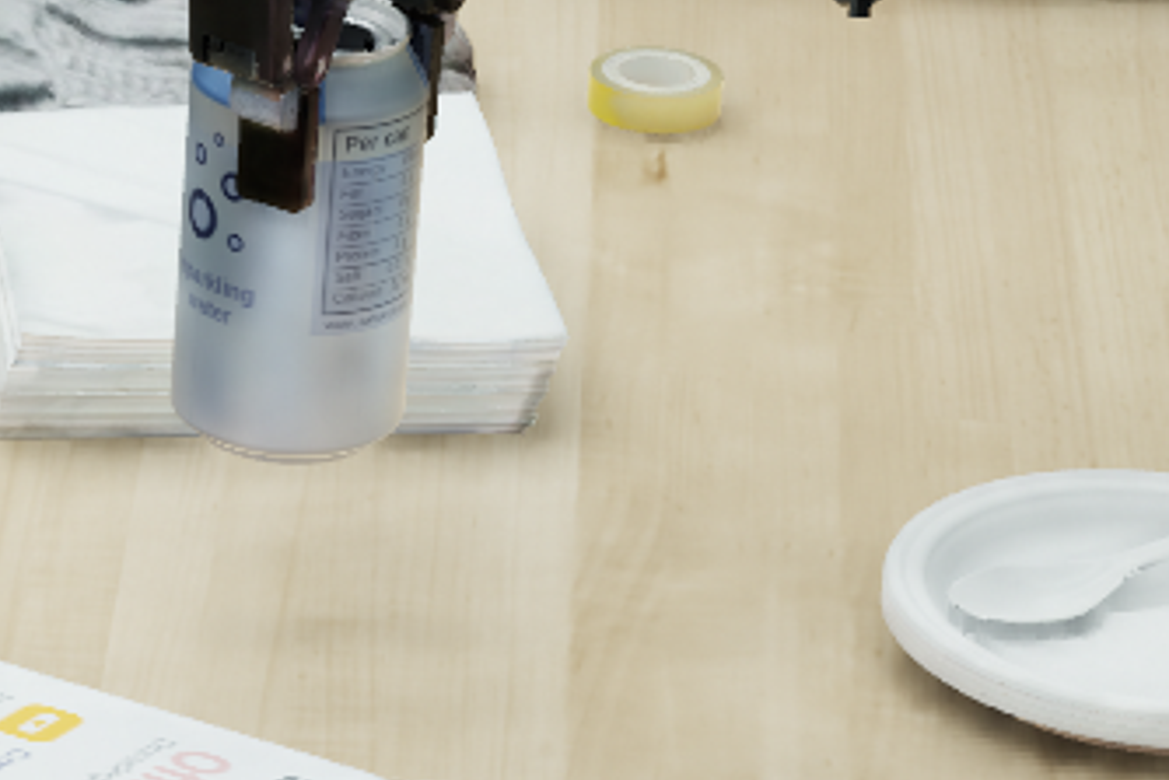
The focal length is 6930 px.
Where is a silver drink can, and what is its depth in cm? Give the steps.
Pixel: (302, 379)
Opposite edges: (182, 219), (415, 237)
Size in the image = sqrt((415 - 182)^2 + (237 - 219)^2) = 234 px
Real size ≈ 6.4 cm
Depth = focal length * real size / size in the image = 6930 * 6.4 / 234 = 189.5 cm
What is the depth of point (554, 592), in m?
2.009
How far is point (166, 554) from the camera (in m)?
2.021
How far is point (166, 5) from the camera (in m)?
2.309
